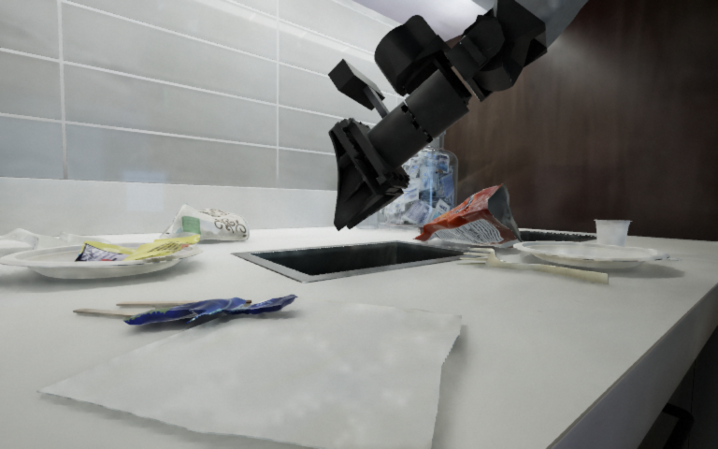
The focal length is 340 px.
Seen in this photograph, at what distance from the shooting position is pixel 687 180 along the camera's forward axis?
71.1cm

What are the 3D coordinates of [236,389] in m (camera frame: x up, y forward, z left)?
(-0.055, 0.113, 0.040)

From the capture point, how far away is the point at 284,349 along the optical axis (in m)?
0.14

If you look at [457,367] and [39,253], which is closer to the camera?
[457,367]

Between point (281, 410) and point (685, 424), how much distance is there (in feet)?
0.99

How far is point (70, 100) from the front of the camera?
598mm

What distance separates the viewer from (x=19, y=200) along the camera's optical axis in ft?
1.81

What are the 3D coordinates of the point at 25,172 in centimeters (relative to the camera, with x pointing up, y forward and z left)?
(8.7, 56.8, 55.7)

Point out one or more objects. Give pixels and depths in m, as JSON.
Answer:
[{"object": "white paper napkin", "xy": [370, 388], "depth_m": 0.112}, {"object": "orange packet", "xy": [486, 210], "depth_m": 0.470}, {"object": "small white plate", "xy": [31, 259], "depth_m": 0.297}, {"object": "plastic fork", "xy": [580, 275], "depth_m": 0.302}, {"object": "torn yellow wrapper", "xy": [104, 253], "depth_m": 0.316}]

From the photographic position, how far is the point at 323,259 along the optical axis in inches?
19.16

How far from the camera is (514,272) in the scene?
332mm

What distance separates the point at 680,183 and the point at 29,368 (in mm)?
1010

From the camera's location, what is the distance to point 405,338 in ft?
0.50

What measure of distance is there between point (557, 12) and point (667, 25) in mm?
694

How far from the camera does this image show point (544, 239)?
2.743ft

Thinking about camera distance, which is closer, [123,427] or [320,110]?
[123,427]

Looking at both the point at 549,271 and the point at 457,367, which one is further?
the point at 549,271

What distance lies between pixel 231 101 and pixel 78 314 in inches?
26.50
